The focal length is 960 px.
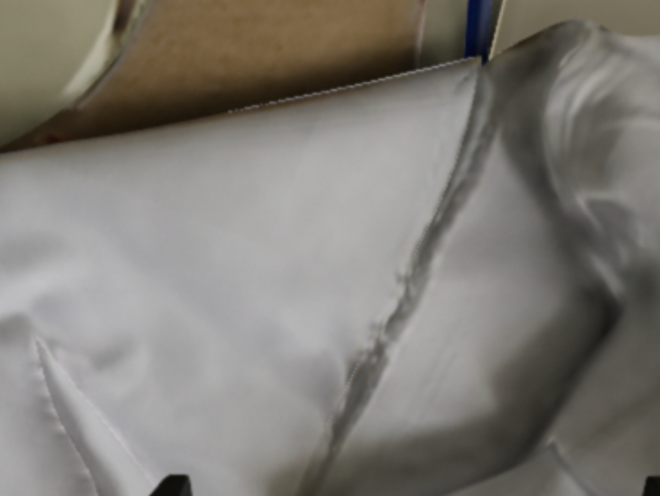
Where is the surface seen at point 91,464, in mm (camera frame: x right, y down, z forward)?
(-67, 61, 272)

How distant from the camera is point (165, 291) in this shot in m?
0.258

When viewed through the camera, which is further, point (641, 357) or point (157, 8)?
point (157, 8)

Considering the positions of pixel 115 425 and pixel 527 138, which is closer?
pixel 527 138

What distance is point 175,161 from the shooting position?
253mm

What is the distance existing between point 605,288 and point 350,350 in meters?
0.068

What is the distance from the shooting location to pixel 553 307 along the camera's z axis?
9.81 inches

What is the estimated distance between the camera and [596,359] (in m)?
0.243

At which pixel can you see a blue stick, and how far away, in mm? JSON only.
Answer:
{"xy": [478, 27], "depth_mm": 255}

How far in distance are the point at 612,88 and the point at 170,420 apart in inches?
5.62

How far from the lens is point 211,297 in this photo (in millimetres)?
255

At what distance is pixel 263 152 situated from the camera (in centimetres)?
25.1

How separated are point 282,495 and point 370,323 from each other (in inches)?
2.12

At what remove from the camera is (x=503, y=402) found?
246mm

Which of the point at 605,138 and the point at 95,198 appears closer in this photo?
the point at 605,138

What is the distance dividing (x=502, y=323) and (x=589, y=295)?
0.079 ft

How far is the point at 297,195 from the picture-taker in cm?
24.9

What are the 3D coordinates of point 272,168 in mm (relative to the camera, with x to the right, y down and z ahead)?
(-15, -20, 250)
